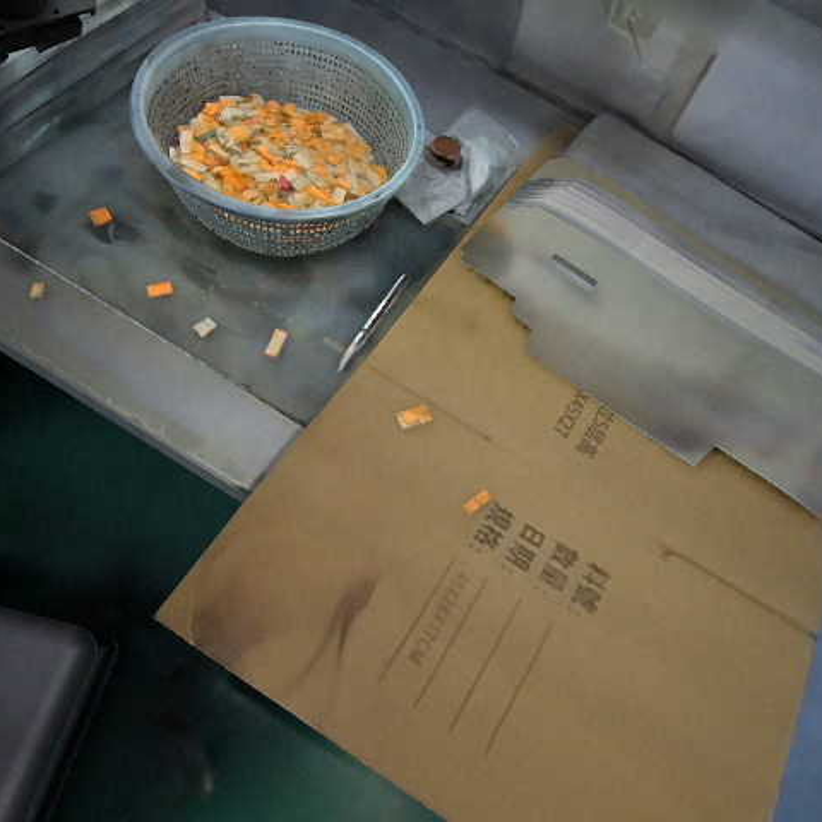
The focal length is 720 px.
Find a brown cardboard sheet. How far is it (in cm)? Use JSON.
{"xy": [634, 559], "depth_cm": 60.7}
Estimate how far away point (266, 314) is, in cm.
67.3
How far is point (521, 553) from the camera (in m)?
0.593
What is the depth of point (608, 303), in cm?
71.1
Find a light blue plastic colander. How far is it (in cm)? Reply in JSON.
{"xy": [339, 43], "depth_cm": 73.6}
